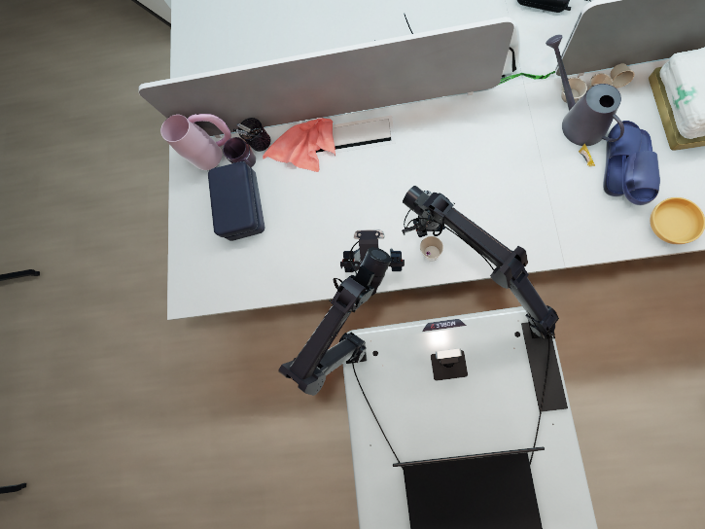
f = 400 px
The spot at (310,98) and the pink jug at (186,142) sit about 0.5m from each other.
The camera is separated from the pink jug at (186,142) by 1.4m.
The estimated distance from the dark watering can at (587,117) to the spot at (253,48) is 1.3m.
The segment joining the spot at (678,162) and the orange cloth at (300,145) has a length of 1.3m.
Relative to the camera, the spot at (310,98) sits at a depth of 1.4m.
From the camera's viewpoint, the farther of the orange cloth at (300,145) and the dark watering can at (587,117) is the orange cloth.
Compared with the spot at (678,162), the spot at (241,7) is farther from the lens by 0.5m.
